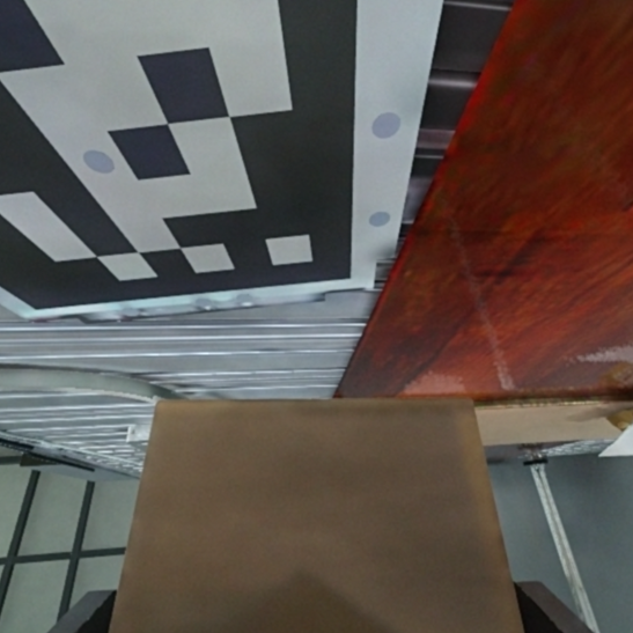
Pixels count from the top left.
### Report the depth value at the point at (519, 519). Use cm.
About 100.5 cm

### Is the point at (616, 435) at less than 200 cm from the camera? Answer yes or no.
Yes

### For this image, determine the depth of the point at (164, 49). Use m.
About 0.079 m

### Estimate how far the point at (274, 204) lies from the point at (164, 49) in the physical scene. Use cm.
About 5.2 cm

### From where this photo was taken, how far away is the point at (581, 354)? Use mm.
About 297 mm

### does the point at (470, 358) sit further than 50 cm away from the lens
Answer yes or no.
No

